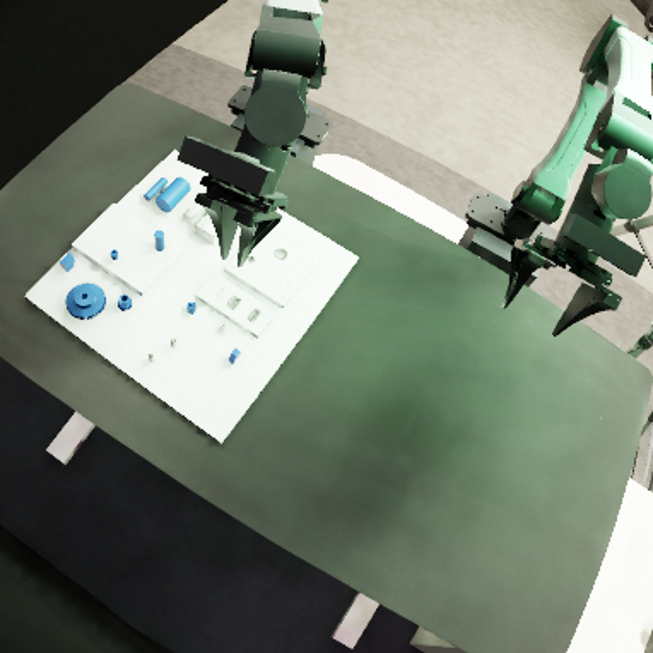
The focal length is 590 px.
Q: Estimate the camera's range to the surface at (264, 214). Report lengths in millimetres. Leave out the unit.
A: 603
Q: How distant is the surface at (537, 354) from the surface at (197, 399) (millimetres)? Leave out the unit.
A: 568
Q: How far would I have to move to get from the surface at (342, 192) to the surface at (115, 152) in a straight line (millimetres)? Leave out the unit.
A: 418
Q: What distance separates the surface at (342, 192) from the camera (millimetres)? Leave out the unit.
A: 1043
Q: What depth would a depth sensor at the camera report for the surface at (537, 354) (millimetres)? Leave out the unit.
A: 972
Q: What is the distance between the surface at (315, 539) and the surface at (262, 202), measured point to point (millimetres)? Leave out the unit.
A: 452
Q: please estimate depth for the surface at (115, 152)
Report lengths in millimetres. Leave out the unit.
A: 992
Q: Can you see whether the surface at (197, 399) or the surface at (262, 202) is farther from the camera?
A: surface at (197, 399)
